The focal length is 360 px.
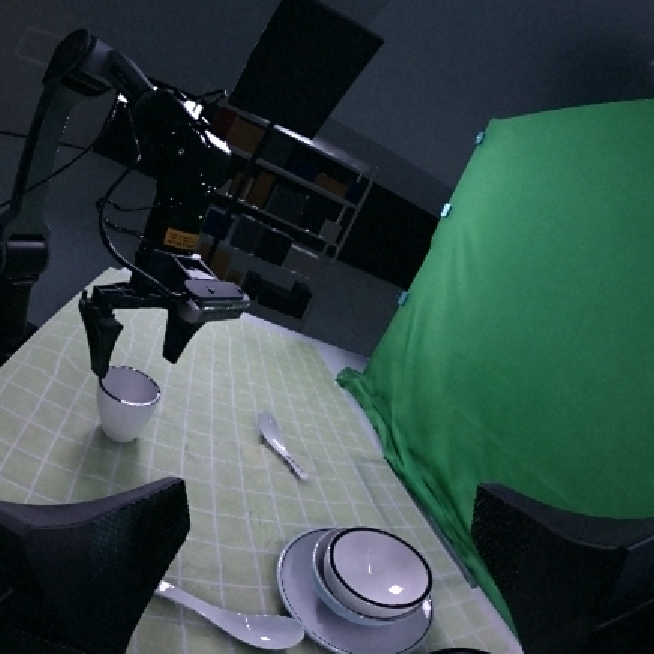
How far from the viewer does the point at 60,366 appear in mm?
428

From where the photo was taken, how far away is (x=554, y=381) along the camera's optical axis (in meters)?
0.432

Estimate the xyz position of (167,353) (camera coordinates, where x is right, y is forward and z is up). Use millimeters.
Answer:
(-193, 413, -36)

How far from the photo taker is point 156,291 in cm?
32.0

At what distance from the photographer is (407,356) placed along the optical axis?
0.758 m

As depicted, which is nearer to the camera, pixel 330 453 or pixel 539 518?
pixel 539 518

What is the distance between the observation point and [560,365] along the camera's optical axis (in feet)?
1.421

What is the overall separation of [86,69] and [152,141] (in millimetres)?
157

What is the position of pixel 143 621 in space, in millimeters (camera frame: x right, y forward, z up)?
(-151, 205, -247)

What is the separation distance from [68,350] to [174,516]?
1.663 feet

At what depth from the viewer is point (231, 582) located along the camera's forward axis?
28.7cm

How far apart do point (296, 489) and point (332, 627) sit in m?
0.211

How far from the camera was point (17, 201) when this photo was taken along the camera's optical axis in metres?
0.345

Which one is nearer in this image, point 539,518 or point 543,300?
point 539,518

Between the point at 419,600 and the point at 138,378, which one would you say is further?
the point at 138,378

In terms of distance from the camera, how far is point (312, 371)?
0.885 m

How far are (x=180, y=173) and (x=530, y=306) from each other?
52.4cm
